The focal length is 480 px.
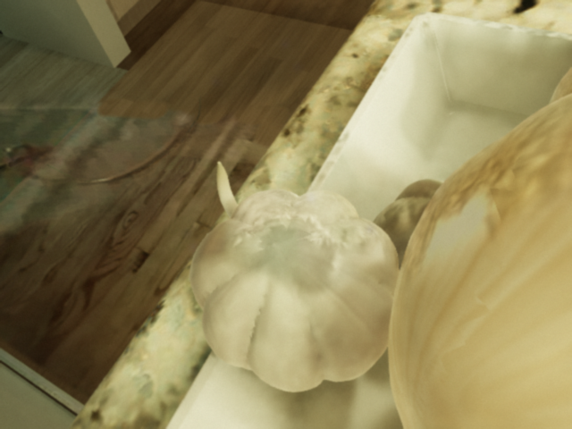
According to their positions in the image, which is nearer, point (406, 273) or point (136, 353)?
point (406, 273)

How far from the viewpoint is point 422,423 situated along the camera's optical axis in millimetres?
67

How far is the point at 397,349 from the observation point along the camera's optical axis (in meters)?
0.076

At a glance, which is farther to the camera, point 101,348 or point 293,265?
point 101,348

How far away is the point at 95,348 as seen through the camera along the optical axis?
1180mm

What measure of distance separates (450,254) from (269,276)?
4.1cm

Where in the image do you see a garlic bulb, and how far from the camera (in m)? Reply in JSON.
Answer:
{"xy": [333, 273], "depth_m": 0.099}

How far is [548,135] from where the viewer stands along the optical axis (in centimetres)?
6.4

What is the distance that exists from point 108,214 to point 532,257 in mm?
1461

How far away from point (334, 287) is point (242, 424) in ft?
0.215

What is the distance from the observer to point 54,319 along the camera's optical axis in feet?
4.078

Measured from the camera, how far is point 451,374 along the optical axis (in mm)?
61

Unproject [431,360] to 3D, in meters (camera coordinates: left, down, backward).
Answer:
(-0.019, 0.019, -0.064)

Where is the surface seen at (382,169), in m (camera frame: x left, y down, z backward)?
(-0.037, -0.017, -0.183)

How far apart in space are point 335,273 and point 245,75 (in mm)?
1639

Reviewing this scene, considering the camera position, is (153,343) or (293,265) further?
(153,343)

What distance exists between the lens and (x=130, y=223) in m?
1.377

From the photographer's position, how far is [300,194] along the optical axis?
0.205 metres
